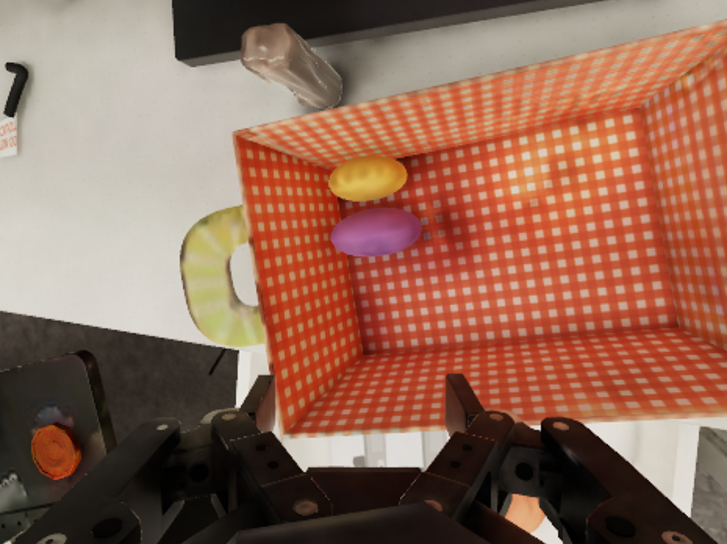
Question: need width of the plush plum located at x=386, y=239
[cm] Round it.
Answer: 3

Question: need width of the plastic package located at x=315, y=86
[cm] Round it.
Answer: 3

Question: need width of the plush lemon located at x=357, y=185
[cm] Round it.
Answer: 3

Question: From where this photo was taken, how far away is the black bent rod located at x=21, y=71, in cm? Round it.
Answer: 43

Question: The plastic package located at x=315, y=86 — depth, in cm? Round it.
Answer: 31

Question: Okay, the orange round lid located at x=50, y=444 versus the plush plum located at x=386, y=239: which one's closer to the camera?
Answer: plush plum

